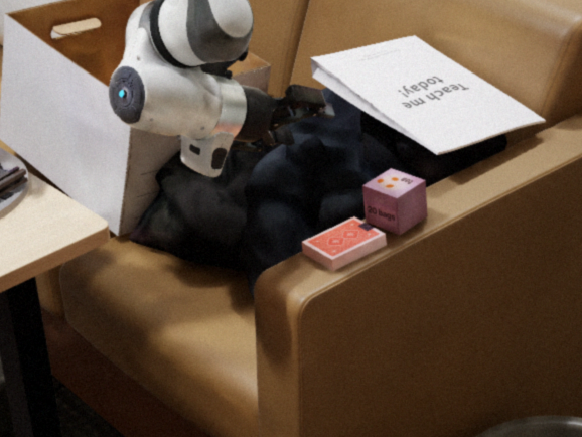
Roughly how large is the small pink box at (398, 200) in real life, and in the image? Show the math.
Actual size: about 8.7 cm
Edge pixels: (364, 203), (426, 199)
Apparent size = sqrt((426 - 364)^2 + (203 - 199)^2) = 62 px
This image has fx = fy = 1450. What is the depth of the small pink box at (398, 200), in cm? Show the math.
Depth = focal length * actual size / apparent size = 1450 * 8.7 / 62 = 203.5 cm
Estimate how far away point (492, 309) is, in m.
2.172
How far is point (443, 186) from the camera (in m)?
2.121
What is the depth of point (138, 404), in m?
2.483
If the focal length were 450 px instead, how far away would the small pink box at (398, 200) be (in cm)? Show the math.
Depth = focal length * actual size / apparent size = 450 * 8.7 / 62 = 63.1 cm
